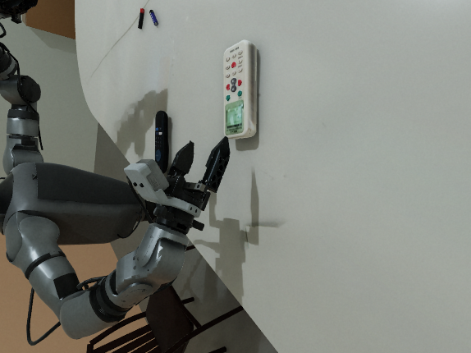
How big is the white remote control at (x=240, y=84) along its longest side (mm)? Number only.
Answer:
132
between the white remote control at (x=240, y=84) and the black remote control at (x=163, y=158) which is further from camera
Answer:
black remote control
